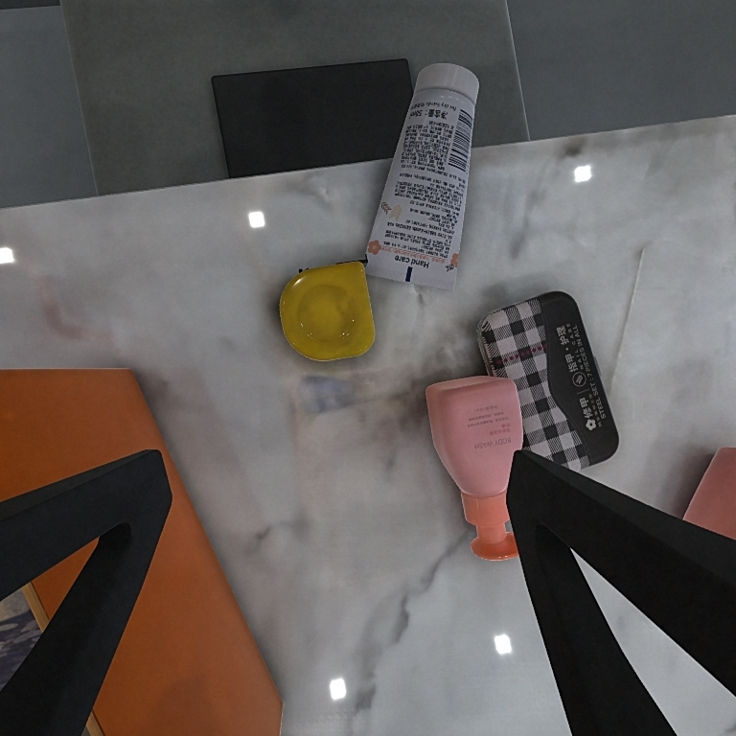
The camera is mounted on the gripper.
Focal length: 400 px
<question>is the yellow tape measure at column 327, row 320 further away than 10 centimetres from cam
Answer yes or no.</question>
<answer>Yes.</answer>
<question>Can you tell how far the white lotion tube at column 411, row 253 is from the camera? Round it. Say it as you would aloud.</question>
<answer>Twenty-two centimetres.</answer>
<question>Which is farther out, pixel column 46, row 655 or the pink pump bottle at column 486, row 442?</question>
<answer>The pink pump bottle at column 486, row 442.</answer>
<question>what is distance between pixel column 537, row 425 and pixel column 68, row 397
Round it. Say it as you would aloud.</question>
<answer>Twenty-two centimetres.</answer>
